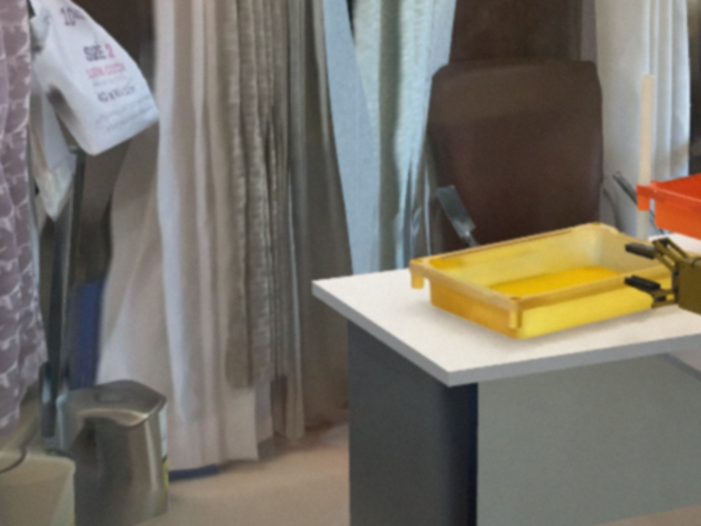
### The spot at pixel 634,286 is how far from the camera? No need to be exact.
3.2 m

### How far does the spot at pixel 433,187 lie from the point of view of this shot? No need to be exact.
4.6 m

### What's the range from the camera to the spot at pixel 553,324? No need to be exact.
3.3 m

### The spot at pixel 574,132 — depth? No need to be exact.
4.7 m

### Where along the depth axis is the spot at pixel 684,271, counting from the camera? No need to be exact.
3.1 m

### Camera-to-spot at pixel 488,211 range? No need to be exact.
4.6 m

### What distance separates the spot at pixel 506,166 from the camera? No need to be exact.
4.6 m

